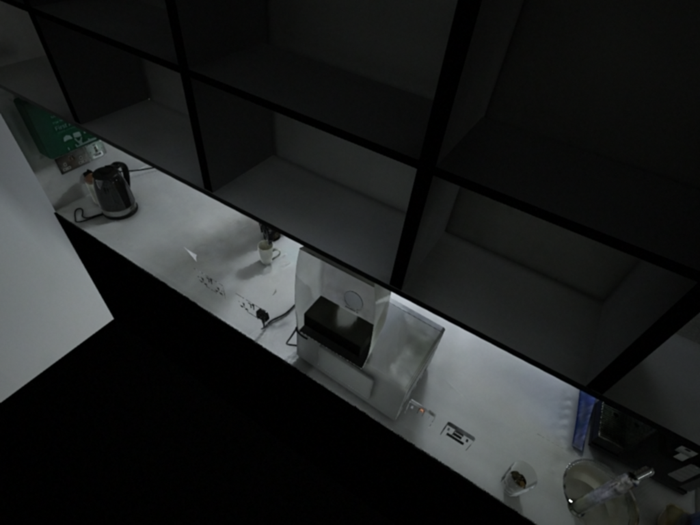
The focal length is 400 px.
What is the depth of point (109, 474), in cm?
201.4
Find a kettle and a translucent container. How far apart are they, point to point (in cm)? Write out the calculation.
Kettle: pixel (107, 179), depth ≈ 186.1 cm
Translucent container: pixel (532, 481), depth ≈ 122.9 cm
Difference across the image ≈ 199.0 cm
Depth difference = 186.1 − 122.9 = 63.2 cm
Total distance = √(difference across the image² + depth difference²) = √(199.0² + 63.2²) = 208.8 cm
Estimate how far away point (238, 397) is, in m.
2.143
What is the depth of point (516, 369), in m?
1.606
